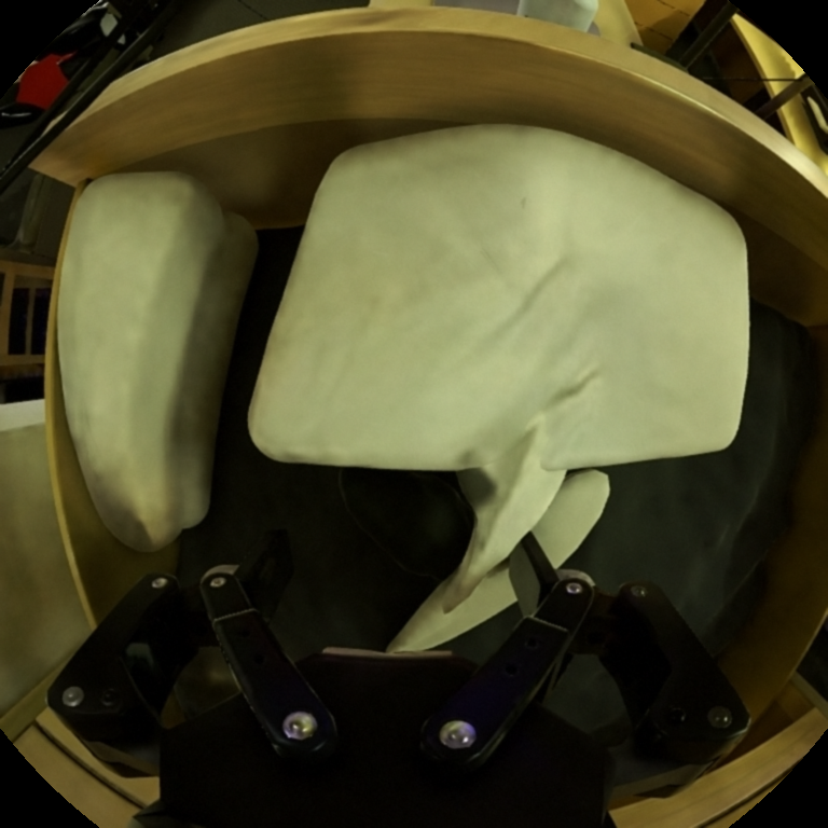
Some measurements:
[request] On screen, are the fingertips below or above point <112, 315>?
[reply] below
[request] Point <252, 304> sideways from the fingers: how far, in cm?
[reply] left by 11.0 centimeters
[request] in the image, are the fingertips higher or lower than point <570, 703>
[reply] higher
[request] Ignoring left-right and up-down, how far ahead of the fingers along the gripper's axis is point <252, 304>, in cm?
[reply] 11.0 centimeters
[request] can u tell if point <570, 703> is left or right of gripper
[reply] right
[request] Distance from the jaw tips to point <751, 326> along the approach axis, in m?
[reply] 0.041 meters
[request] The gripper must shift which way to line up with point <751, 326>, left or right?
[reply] right
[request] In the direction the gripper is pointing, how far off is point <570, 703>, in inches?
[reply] 1.1 inches
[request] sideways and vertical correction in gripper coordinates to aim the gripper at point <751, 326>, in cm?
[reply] right by 24.0 centimeters, up by 10.6 centimeters
